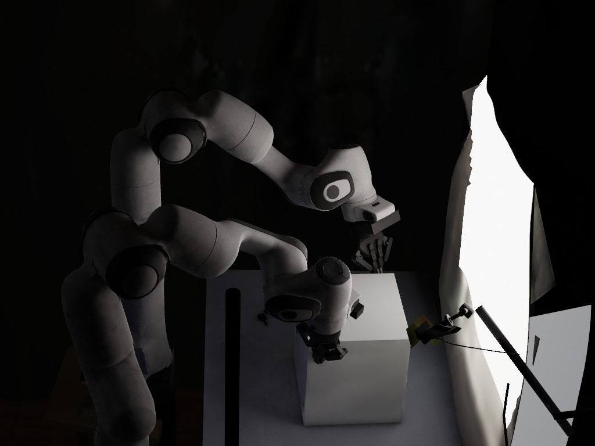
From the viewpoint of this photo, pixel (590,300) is 3.02 m away.
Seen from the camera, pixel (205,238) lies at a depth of 2.45 m.
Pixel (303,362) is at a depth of 3.01 m.
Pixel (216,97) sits 2.82 m from the camera.
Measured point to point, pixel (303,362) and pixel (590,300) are 0.68 m apart.
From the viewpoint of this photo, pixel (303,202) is 3.02 m away.
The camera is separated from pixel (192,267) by 2.47 m.
